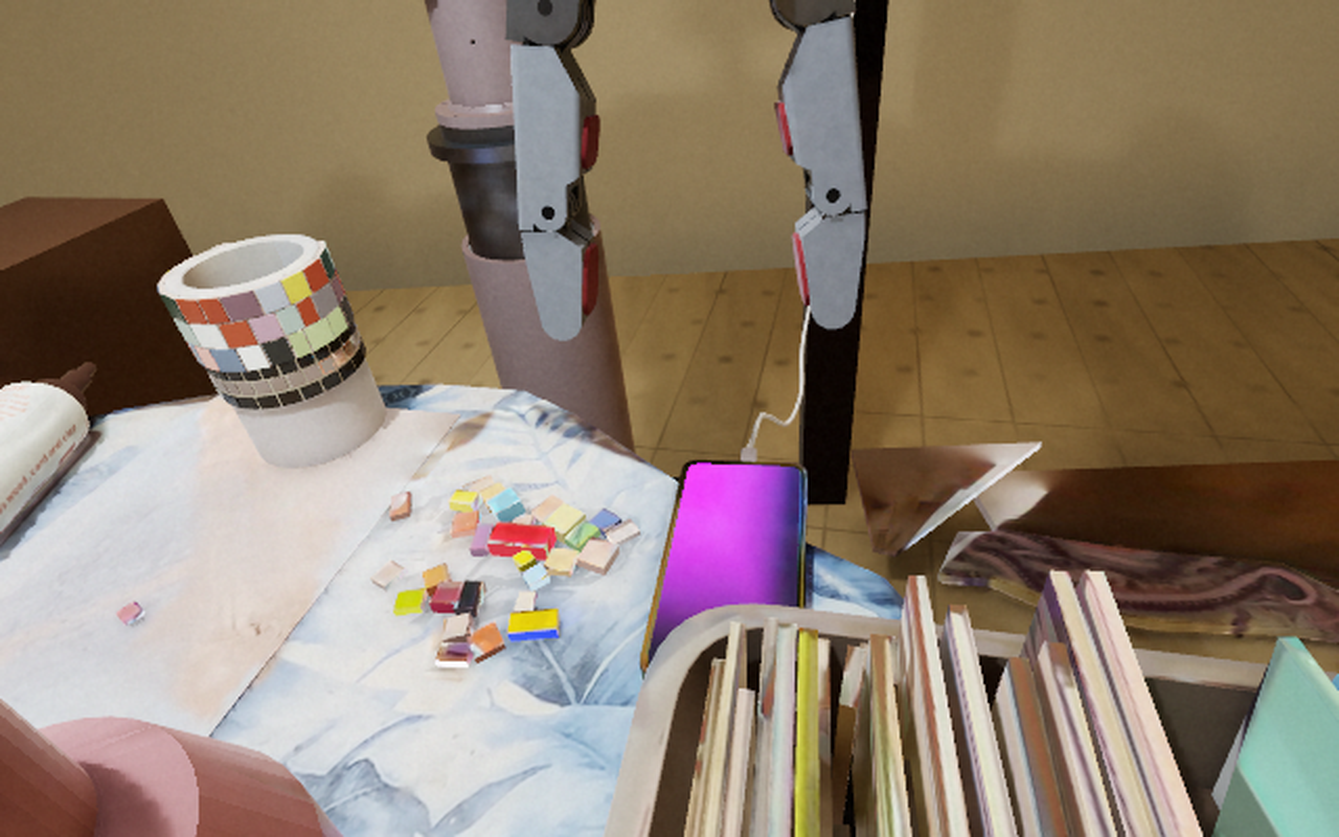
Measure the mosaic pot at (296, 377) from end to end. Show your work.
Actual span ≈ 17.0 cm
Edges: (229, 242), (337, 458)
Apparent span = √((337 - 229)² + (458 - 242)²) = 241 px
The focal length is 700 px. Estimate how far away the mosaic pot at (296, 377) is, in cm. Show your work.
Distance from the camera = focal length × actual span / apparent span = 700 × 17.0 / 241 = 49.4 cm
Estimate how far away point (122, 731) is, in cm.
11.5
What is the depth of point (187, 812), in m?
0.10
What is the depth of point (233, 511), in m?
0.49
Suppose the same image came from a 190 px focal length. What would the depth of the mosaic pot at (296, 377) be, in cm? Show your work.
Distance from the camera = focal length × actual span / apparent span = 190 × 17.0 / 241 = 13.4 cm
